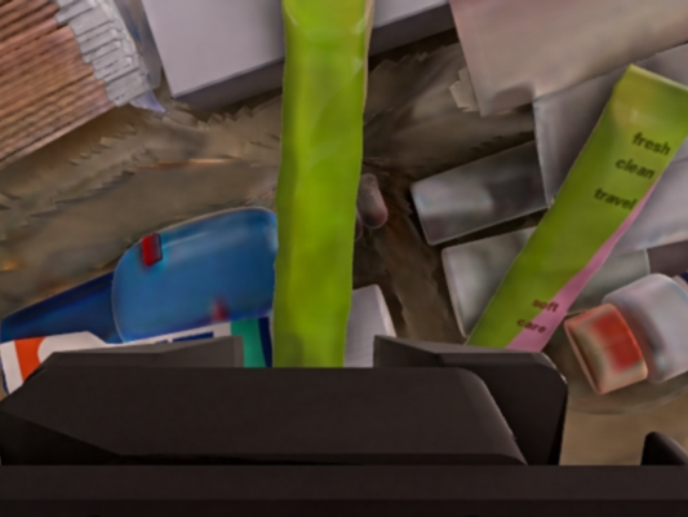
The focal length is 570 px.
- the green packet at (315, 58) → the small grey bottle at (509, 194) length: 0.083 m
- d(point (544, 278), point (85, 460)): 0.143 m
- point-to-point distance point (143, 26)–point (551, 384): 0.169 m
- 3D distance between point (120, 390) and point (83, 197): 0.135 m
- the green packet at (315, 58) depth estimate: 0.161 m
